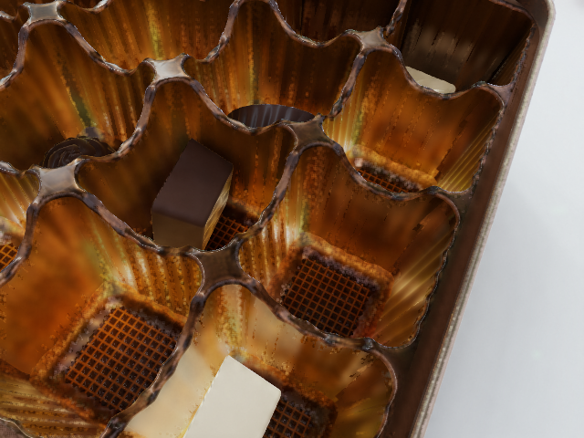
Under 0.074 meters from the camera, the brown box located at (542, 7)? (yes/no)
No.
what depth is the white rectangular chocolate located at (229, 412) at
Approximately 0.091 meters.
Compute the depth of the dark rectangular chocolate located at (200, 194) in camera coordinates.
Approximately 0.129 meters.
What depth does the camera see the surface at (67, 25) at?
Approximately 0.130 meters.
